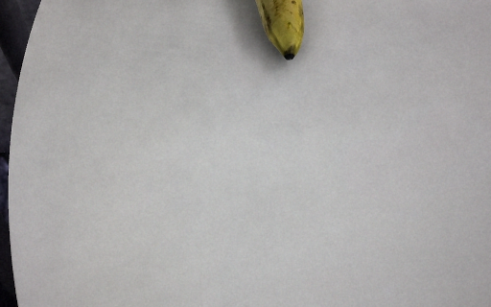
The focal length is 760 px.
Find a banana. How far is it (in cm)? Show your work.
Pixel: (290, 30)
Endpoints: (264, 30), (303, 30)
Apparent size = 303 - 264 = 39 px
Physical size: about 3.2 cm
Depth = focal length * physical size / apparent size = 760 * 3.2 / 39 = 62.4 cm
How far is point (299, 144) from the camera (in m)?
0.595
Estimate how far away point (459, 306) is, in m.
0.531
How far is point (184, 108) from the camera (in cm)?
61.2
